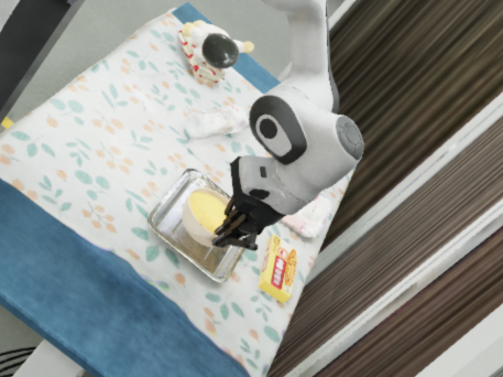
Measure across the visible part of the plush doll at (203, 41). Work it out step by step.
Physical span: about 14.1 cm
Edges: (182, 31), (238, 57)
Span in the image = sqrt((238 - 182)^2 + (57 - 31)^2) = 62 px
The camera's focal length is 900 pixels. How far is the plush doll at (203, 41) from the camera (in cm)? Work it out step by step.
Depth = focal length * physical span / span in the image = 900 * 14.1 / 62 = 204.7 cm
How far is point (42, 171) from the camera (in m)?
1.501
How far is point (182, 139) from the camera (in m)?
1.845
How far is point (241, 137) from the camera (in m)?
2.004
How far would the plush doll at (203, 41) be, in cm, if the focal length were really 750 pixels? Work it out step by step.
Depth = focal length * physical span / span in the image = 750 * 14.1 / 62 = 170.6 cm
